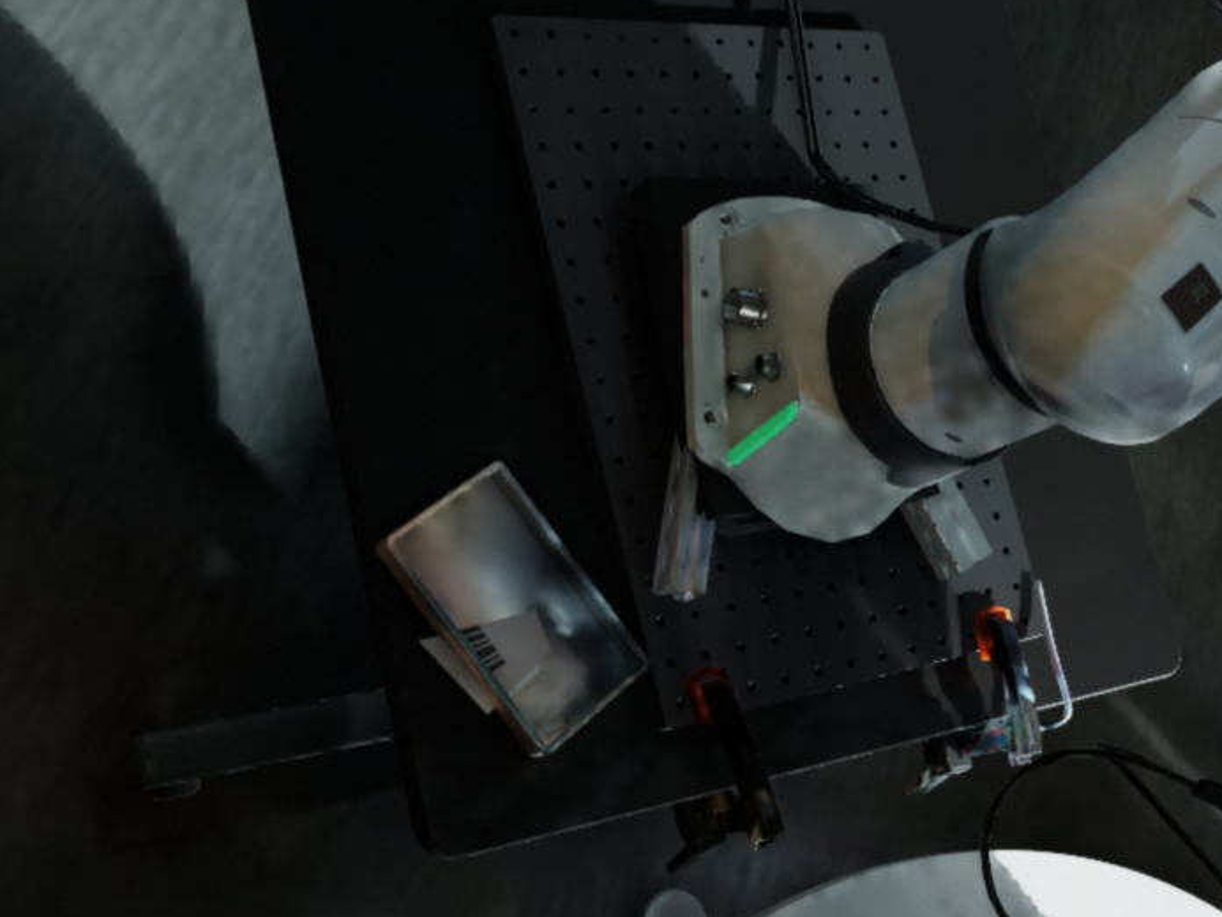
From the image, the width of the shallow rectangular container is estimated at 10 cm.
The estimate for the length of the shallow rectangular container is 15 cm.
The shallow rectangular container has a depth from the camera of 90 cm.
